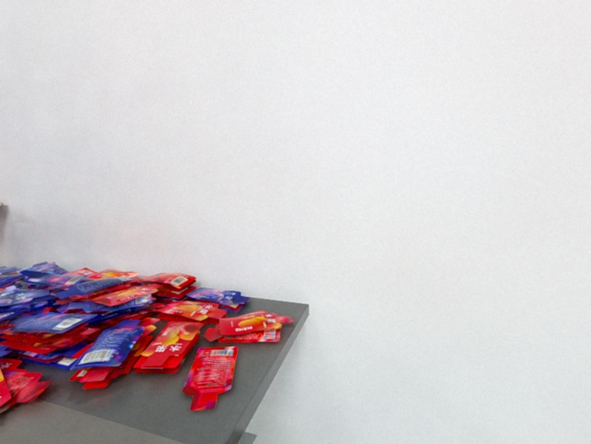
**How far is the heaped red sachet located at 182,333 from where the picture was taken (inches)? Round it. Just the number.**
21

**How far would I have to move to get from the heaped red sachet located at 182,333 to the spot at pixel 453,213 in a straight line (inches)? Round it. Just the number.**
21

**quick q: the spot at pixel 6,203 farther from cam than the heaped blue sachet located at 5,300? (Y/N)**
Y.

